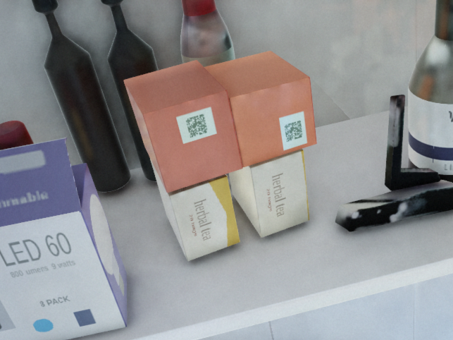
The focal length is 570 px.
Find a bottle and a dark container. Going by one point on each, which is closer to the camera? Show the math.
Bottle: pixel (452, 57), depth ≈ 52.6 cm
Dark container: pixel (98, 150), depth ≈ 65.9 cm
Comparison: 52.6 < 65.9
Closer to the camera: bottle
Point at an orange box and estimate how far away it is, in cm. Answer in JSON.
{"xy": [182, 137], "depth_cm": 49.3}
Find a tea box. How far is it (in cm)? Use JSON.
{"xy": [263, 195], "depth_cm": 55.4}
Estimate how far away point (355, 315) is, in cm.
98.4
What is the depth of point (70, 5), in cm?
61.5
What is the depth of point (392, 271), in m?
0.523
